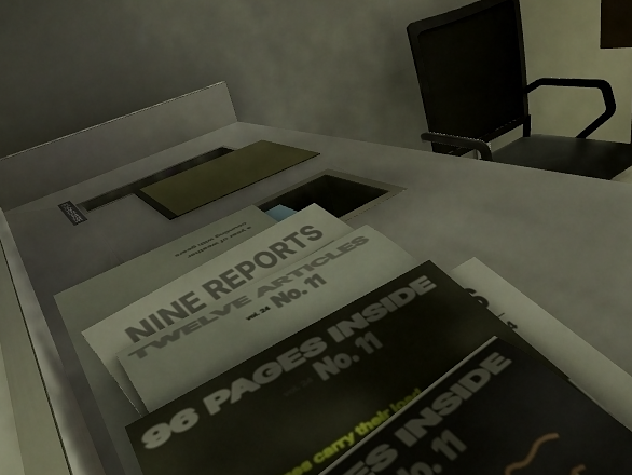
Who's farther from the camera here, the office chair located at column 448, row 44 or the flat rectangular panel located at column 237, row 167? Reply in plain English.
Probably the office chair.
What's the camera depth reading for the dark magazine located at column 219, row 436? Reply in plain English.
The camera is 25.5cm from the dark magazine located at column 219, row 436.
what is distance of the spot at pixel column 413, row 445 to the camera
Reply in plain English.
The depth is 23.7cm.
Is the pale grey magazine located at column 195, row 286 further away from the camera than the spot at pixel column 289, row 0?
no
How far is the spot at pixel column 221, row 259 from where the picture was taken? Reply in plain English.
I'd estimate 38.8cm.
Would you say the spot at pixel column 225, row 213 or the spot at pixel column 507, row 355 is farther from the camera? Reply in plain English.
The spot at pixel column 225, row 213 sits farther back.
